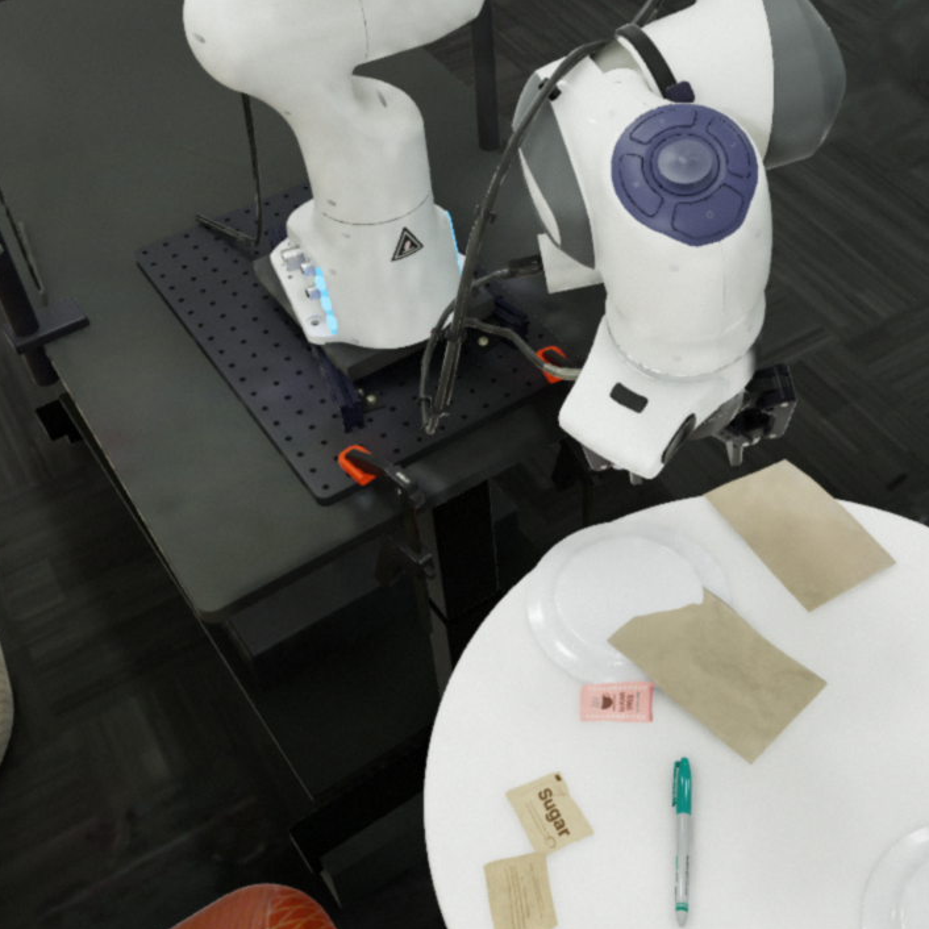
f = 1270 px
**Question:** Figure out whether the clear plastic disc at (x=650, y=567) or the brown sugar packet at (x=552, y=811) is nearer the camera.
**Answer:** The brown sugar packet.

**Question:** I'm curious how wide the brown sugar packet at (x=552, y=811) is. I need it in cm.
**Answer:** Approx. 4.6 cm.

